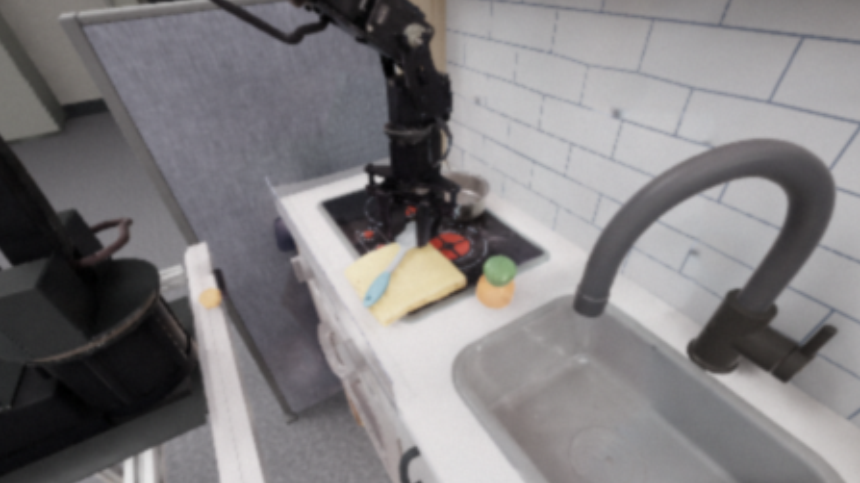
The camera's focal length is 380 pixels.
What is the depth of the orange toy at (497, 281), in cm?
37.3
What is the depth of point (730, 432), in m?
0.299
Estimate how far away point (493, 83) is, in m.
0.469
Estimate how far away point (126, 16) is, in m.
0.438
